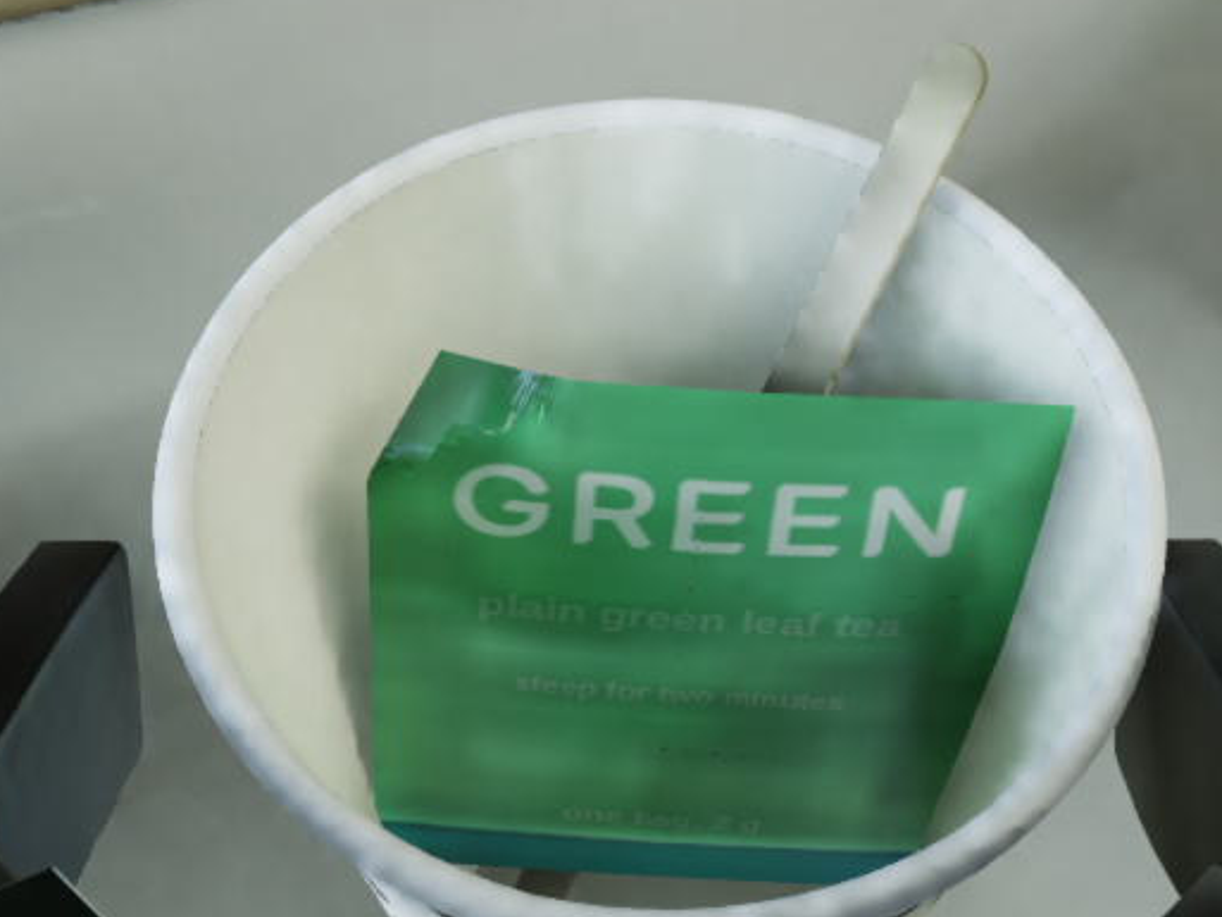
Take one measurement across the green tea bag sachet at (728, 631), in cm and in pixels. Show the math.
Actual span ≈ 6.3 cm
Edge pixels: (369, 600), (997, 655)
Span in pixels = √((997 − 369)² + (655 − 600)²) = 630 px
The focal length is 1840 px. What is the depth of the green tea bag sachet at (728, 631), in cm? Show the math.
Depth = focal length × actual span / span in pixels = 1840 × 6.3 / 630 = 18.4 cm
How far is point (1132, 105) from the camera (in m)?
0.358
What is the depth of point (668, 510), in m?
0.170
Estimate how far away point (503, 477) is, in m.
0.169
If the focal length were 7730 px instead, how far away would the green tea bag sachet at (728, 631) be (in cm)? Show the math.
Depth = focal length × actual span / span in pixels = 7730 × 6.3 / 630 = 77.3 cm
